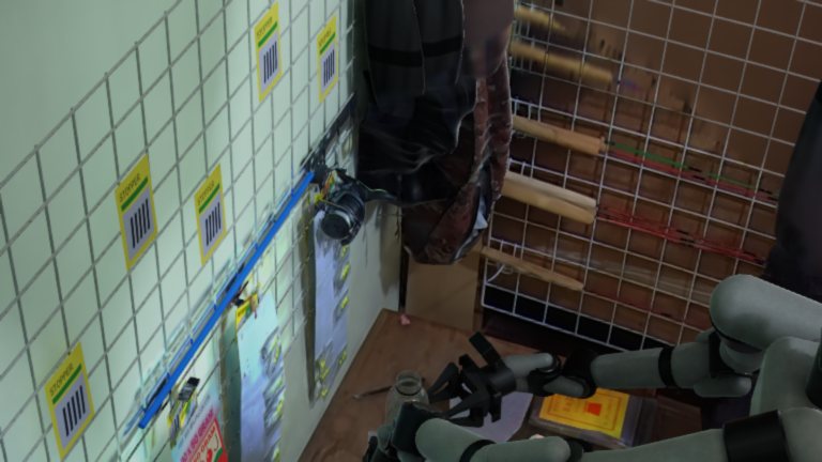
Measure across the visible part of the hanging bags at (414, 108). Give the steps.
Actual span ≈ 14.7 cm
Edge pixels: (367, 107), (471, 110)
Span in pixels = √((471 - 367)² + (110 - 107)²) = 104 px
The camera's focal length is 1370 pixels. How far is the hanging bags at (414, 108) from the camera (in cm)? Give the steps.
Distance from the camera = focal length · actual span / span in pixels = 1370 · 14.7 / 104 = 193.6 cm
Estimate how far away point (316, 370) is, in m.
2.09
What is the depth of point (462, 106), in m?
1.91
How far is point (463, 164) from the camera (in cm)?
205.8
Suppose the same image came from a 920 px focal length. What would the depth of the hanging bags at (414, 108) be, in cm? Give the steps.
Distance from the camera = focal length · actual span / span in pixels = 920 · 14.7 / 104 = 130.0 cm
